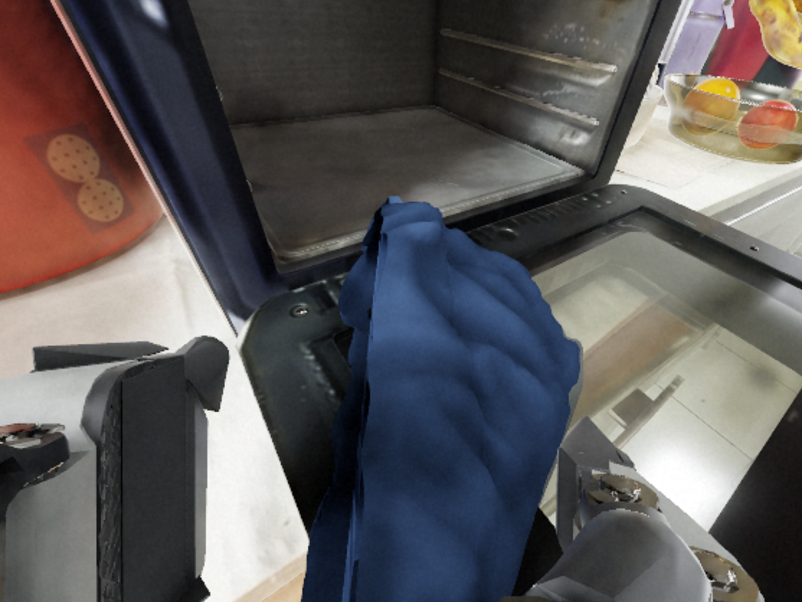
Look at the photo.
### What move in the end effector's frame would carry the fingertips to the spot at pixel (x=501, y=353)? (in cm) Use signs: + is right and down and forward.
3.2, -2.3, 1.6

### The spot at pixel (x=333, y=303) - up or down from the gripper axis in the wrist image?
up

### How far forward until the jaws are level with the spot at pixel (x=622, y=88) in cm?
15.9

